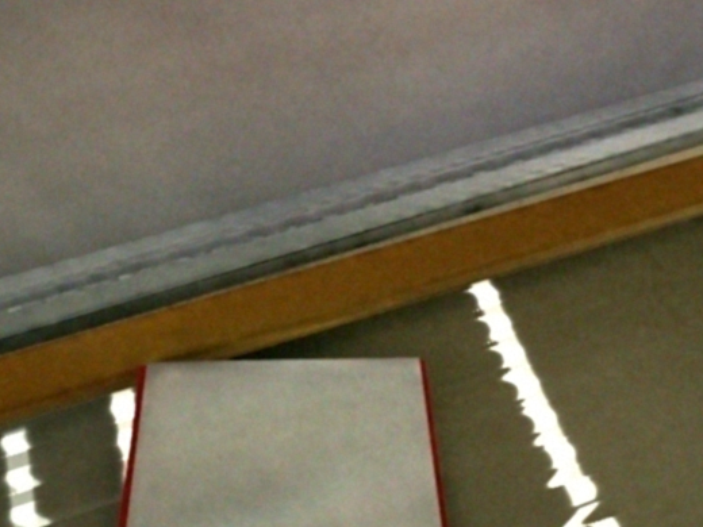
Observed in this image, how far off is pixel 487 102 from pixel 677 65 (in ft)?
0.36

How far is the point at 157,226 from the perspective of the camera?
0.21 m

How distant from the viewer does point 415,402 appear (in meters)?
0.12

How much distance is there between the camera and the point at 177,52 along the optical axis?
0.15 m

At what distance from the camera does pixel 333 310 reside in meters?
0.13

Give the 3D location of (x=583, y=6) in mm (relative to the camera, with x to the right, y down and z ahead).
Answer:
(89, -102, 204)

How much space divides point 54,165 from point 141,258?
0.178ft

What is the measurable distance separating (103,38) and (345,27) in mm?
79

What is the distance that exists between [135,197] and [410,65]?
12.1cm

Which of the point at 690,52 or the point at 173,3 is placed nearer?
the point at 173,3

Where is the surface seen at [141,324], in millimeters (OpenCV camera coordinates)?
(-58, 17, 127)

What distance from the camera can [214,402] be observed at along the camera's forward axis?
0.11 meters

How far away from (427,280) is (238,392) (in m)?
0.06

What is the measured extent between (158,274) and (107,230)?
0.04 metres

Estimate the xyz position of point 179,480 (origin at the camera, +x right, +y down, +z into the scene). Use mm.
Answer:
(-38, 47, 104)

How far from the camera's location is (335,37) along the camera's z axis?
0.17 m

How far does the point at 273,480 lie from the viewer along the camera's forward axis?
10.6 centimetres

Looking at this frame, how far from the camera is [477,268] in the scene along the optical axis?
0.14 m

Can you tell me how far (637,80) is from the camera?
10.24 inches
